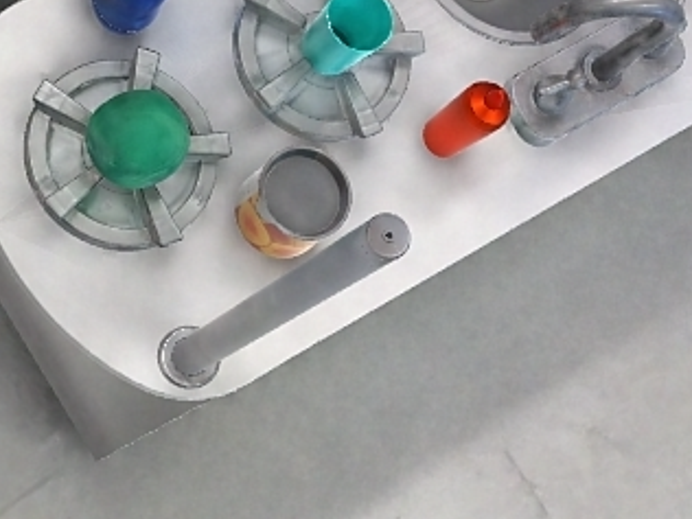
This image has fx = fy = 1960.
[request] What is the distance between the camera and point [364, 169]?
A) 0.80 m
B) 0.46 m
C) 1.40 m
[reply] C
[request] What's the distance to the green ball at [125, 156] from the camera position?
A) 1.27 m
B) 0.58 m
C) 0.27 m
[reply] A
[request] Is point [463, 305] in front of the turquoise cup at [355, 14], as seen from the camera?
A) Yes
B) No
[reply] B
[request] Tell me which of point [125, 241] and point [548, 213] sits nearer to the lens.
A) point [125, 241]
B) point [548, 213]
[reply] A
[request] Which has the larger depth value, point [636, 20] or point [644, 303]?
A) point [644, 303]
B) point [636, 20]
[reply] A
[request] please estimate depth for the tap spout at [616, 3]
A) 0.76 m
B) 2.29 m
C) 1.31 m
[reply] C
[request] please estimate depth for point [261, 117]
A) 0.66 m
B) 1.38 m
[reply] B
